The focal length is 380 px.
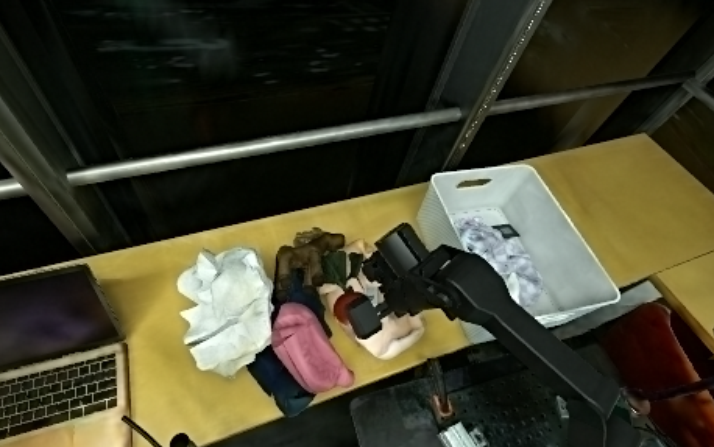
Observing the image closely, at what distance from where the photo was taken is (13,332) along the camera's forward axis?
607mm

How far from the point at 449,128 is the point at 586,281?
52.3cm

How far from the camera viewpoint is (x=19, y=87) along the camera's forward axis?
1.930ft

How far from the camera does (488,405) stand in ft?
2.510

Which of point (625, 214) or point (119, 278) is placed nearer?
point (119, 278)

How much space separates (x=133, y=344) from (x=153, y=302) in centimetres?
9.3

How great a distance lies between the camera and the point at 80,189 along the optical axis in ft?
2.509

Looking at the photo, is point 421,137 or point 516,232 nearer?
point 516,232

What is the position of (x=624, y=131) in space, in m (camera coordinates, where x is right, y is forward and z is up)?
(1.094, 1.650, 0.377)

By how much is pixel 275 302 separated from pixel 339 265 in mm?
161

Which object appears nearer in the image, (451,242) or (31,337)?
(31,337)

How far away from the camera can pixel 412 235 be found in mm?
523

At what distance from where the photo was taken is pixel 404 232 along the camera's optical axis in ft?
1.698

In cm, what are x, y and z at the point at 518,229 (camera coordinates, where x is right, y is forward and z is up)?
(43.2, 105.7, -1.9)

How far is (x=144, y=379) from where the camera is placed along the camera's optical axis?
0.690 m

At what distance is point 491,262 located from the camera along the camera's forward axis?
35.12 inches

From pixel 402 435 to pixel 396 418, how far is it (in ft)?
0.100
